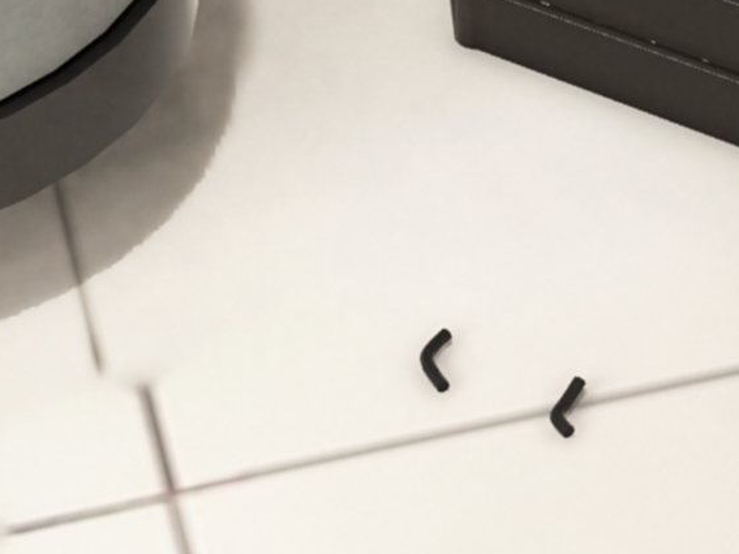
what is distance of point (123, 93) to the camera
1.23 m.
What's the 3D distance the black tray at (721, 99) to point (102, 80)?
0.26 m.
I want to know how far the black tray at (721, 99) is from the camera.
1.29 m.
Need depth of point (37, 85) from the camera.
1.20 m.
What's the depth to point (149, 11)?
1.24 m.
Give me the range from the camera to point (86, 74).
1.21 m.
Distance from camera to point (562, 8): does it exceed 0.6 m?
Yes.
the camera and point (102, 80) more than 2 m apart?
No.
